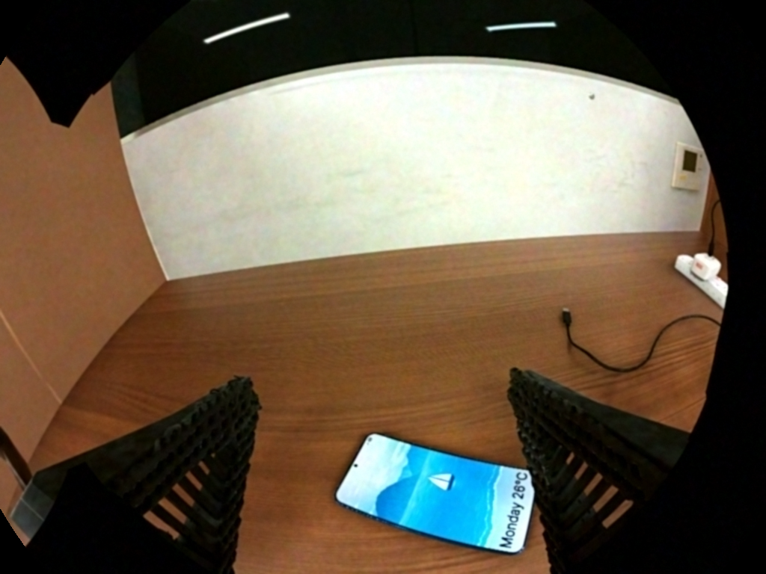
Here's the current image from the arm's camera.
Relative to the jaws, the side-to-side position of the black charger cable seen at column 578, row 347 is twenty-three centimetres right.
Seen from the wrist camera, point column 423, row 362 is offset from the fingertips by five centimetres right.
The lateral shift required before the jaws line up with point column 703, row 374 is forty-two centimetres right.
Measured against the claw, the blue screen phone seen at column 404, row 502 lies right.
